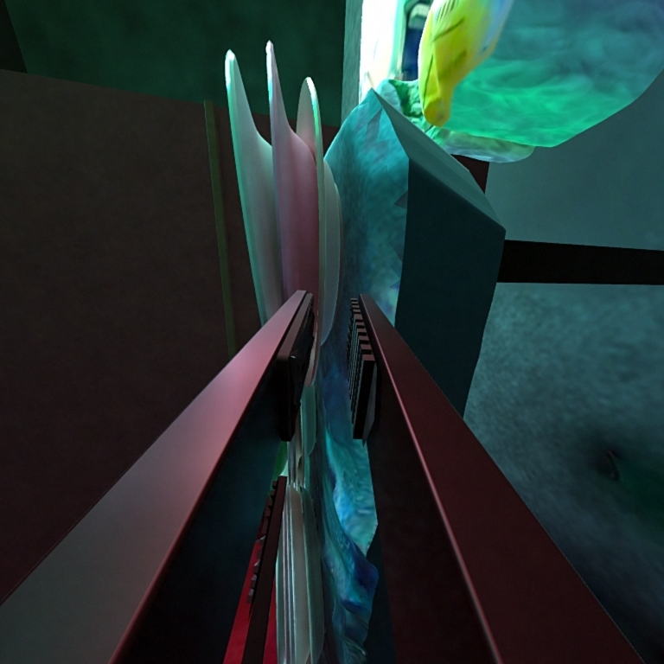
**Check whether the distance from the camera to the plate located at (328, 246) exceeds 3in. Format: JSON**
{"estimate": true}

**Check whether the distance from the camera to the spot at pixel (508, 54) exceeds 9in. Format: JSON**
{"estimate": true}

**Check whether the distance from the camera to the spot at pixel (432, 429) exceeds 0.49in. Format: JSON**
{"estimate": true}

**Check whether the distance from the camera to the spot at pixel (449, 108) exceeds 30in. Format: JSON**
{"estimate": false}

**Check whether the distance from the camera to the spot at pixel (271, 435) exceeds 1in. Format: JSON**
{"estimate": true}

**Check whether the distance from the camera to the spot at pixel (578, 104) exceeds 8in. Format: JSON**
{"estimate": true}

